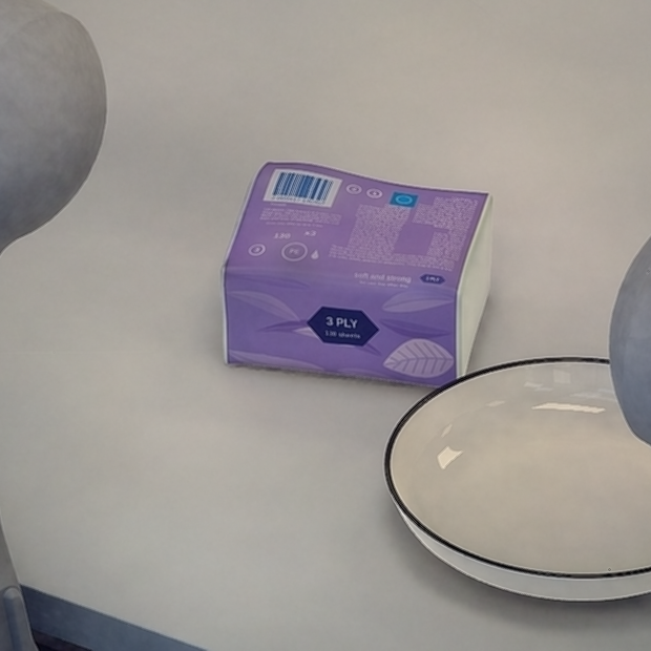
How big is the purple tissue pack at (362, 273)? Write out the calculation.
True size ≈ 14.5 cm
Endpoints: (223, 258), (490, 288)
Size in pixels = √((490 - 223)² + (288 - 258)²) = 269 px
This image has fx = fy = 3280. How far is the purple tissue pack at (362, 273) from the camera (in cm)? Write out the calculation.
Distance from the camera = focal length × true size / size in pixels = 3280 × 14.5 / 269 = 176.8 cm
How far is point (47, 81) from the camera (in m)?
1.275
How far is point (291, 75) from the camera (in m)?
1.957
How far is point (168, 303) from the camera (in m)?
1.742
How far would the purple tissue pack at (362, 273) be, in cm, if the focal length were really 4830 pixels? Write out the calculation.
Distance from the camera = focal length × true size / size in pixels = 4830 × 14.5 / 269 = 260.4 cm
